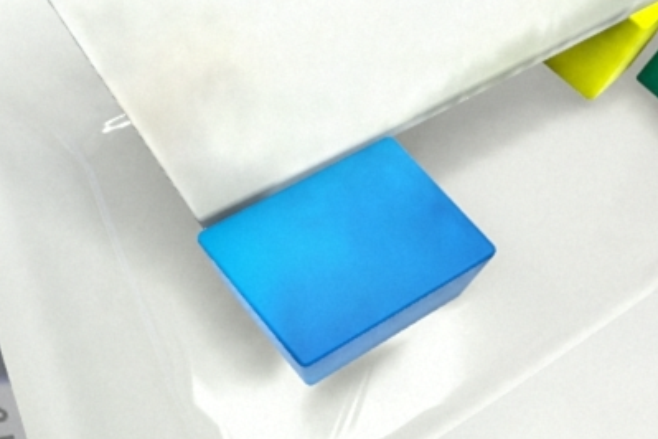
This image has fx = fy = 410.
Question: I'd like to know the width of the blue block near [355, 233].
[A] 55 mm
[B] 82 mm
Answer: [A] 55 mm

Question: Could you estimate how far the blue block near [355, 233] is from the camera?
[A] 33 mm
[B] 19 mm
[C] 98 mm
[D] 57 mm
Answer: [C] 98 mm

